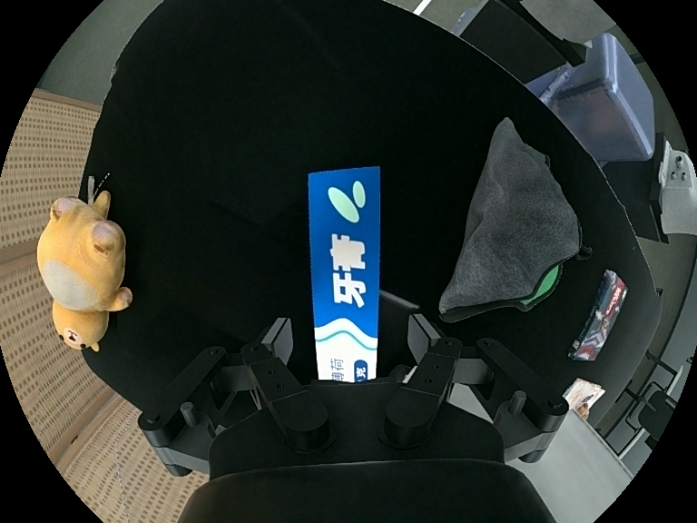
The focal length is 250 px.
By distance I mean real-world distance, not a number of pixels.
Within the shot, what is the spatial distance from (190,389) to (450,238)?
229 millimetres

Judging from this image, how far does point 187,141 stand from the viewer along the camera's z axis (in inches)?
7.49

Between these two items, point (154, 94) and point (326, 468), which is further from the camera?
point (154, 94)

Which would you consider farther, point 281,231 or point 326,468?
point 281,231

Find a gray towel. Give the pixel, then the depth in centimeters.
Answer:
[522, 256], 21.0 centimeters

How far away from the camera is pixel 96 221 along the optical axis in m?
0.15

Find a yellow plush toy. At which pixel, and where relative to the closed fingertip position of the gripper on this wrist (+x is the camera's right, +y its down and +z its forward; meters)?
(79, 304), offset (-0.275, 0.001, -0.010)

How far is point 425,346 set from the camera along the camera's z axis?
0.375 feet

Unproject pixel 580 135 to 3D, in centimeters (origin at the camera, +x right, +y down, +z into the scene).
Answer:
(48.6, -26.3, 30.4)

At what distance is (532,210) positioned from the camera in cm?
19.3

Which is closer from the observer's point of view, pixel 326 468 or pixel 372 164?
pixel 326 468

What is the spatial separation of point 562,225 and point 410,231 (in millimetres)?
170

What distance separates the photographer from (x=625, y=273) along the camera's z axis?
0.25m

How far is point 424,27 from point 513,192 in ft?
0.64

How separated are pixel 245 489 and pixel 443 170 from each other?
0.24 m

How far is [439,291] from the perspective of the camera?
0.771 ft

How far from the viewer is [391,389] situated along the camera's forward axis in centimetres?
7.5

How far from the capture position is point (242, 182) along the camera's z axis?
0.20 m

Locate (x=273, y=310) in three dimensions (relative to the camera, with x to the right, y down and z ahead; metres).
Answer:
(-0.074, 0.048, 0.234)
